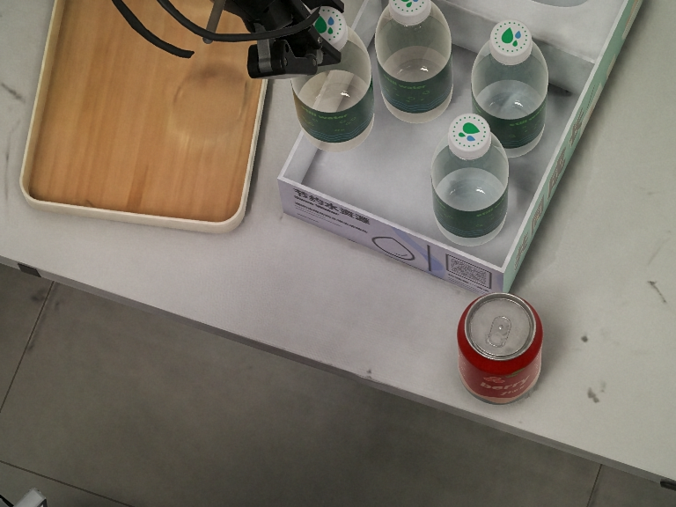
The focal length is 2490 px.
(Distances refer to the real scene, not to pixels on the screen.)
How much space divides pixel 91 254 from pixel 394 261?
0.250 metres

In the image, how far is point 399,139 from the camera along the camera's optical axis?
2067mm

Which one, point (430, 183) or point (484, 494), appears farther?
point (484, 494)

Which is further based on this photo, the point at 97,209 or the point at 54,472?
the point at 54,472

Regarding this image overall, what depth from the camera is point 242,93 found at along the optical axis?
208.5 centimetres

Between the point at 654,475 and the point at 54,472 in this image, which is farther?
the point at 54,472

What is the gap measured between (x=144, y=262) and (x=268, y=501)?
53.9cm

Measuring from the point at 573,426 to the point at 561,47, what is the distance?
0.304m

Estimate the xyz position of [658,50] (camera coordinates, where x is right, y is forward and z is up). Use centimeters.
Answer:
(26.8, 208.3, 17.0)

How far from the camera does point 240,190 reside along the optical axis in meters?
2.057

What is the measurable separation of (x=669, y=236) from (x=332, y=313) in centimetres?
28.2

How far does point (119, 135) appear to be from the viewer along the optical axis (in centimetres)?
207.9

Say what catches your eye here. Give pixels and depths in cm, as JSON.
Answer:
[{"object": "red drink can", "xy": [505, 368], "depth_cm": 189.4}, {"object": "water bottle", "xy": [411, 77], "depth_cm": 196.8}]

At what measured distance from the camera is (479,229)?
1.984 m

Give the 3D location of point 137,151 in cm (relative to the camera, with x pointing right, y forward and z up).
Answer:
(-16.7, 207.3, 8.5)

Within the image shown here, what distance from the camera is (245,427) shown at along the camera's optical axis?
8.355ft

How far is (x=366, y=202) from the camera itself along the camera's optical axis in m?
2.051

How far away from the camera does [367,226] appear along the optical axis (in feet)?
6.531
